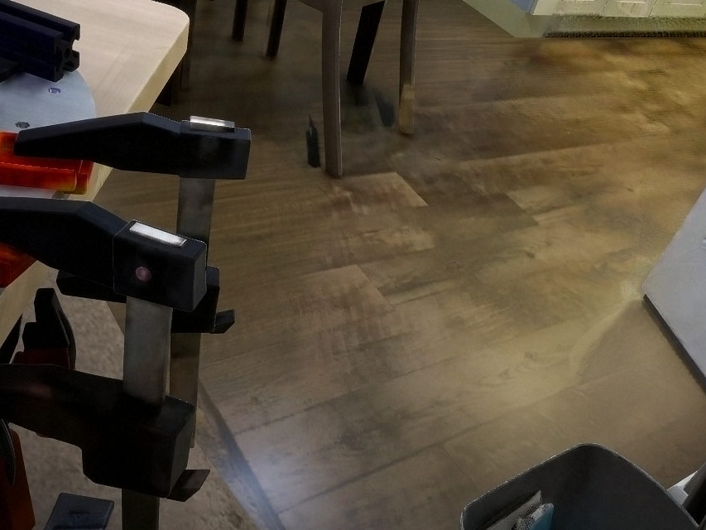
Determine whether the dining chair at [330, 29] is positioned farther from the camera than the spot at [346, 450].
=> yep
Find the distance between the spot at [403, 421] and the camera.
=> about 127 cm
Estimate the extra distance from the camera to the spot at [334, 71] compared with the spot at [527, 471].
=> about 84 cm
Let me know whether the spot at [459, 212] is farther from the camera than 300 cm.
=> nope
